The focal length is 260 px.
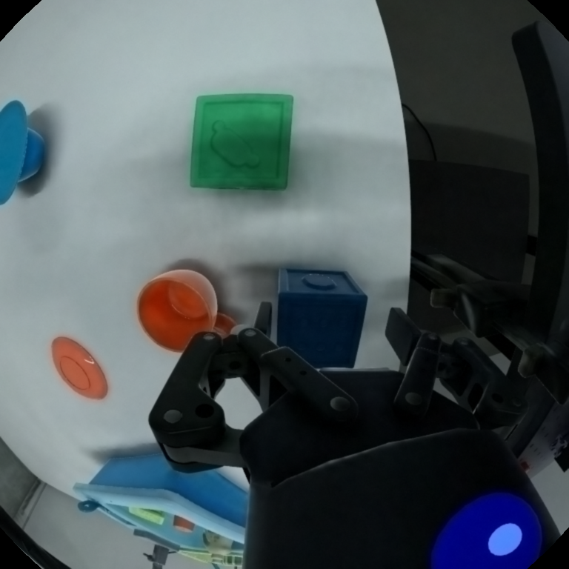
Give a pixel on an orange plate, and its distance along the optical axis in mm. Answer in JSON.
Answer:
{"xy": [81, 366], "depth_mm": 226}

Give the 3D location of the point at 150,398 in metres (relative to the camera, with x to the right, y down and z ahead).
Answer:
(-0.153, 0.131, 0.248)

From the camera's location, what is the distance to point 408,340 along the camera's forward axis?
0.421 ft

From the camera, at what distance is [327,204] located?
18.2cm

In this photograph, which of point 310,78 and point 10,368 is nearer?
point 310,78

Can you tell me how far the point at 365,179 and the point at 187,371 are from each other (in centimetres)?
17.1

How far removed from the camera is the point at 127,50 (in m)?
0.128

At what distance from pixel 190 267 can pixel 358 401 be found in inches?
6.46

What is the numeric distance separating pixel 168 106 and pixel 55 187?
0.141 m

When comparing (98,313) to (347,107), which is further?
(98,313)

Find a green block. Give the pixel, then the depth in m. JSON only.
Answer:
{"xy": [233, 145], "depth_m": 0.120}

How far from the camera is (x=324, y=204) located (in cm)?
18.2

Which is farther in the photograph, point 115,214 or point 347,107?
point 115,214

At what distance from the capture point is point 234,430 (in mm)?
72

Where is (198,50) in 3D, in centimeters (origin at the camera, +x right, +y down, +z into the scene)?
(-6.8, -18.5, 13.6)

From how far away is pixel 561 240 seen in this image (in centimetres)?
8.1

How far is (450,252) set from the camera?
2.159 ft

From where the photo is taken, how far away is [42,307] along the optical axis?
0.689ft

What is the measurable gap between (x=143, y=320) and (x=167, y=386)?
114mm
